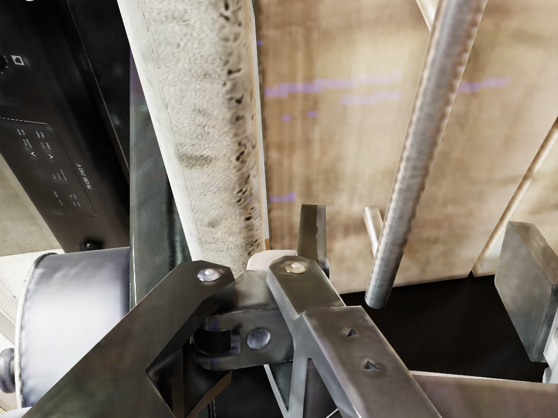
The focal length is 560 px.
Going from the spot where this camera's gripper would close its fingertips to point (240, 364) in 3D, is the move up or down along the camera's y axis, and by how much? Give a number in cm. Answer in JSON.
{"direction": "down", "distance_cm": 2.5}

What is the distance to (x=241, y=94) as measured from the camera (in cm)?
15.5

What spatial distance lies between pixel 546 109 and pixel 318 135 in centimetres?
9.8

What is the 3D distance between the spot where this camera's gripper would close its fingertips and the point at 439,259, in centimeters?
18.1

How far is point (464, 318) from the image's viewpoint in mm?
351

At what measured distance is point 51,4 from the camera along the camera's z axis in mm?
657

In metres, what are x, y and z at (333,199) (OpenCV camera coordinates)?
(0.026, -0.005, 0.270)

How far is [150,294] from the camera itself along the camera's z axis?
110 millimetres

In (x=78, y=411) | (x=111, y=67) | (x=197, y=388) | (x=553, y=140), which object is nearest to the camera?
(x=78, y=411)

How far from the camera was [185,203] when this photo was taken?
193mm

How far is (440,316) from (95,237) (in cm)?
83.5

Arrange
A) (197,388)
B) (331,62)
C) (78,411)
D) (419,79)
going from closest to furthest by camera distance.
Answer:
(78,411) < (197,388) < (419,79) < (331,62)

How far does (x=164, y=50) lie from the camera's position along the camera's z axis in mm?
137

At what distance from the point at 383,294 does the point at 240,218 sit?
0.351 ft

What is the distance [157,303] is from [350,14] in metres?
0.121

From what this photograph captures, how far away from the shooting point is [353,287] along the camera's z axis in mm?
355

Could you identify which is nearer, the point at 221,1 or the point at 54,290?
the point at 221,1

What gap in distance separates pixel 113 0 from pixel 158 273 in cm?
42.9

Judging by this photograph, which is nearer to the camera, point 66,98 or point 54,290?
point 54,290

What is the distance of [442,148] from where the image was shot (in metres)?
0.249

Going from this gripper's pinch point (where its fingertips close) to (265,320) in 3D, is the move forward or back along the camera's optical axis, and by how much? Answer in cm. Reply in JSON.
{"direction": "back", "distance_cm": 5.0}

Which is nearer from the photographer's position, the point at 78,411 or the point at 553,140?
the point at 78,411

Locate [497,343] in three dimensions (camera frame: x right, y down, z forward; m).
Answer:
(0.133, 0.082, 0.341)

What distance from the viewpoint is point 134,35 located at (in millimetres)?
138

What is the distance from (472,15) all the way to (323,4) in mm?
52

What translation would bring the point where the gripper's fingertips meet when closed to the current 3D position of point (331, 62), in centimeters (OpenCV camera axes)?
(-2.0, -6.0, 2.9)

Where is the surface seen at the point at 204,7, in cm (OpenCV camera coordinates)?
(-1.7, -4.6, 12.8)
